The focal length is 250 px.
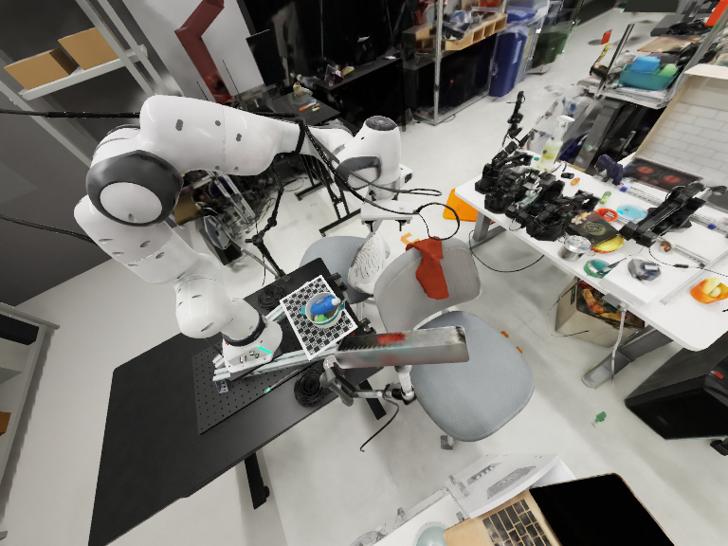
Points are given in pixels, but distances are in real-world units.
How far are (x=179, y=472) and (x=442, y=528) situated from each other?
0.86 meters

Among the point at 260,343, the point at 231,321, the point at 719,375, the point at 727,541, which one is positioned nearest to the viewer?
the point at 231,321

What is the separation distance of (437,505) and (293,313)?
0.84 metres

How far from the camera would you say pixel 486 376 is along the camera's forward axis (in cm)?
104.3

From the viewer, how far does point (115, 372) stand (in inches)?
41.81

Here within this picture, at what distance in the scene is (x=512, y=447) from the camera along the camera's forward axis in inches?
49.54

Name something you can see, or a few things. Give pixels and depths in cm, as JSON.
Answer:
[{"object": "checkerboard calibration board", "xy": [292, 307], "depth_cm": 99.5}]

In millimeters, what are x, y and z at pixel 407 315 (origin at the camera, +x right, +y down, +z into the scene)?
(177, 173, 1027)

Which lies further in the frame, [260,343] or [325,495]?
[325,495]

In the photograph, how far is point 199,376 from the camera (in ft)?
3.13

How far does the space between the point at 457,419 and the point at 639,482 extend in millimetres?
942

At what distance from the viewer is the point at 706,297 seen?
87.2 cm

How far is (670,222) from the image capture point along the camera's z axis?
1.07 meters

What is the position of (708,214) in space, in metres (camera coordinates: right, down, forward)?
(1.542, -0.261, 1.119)

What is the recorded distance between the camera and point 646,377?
1.32 metres

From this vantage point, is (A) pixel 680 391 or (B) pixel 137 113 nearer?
(B) pixel 137 113

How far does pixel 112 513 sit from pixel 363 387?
103.8 cm

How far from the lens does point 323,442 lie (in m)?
1.43
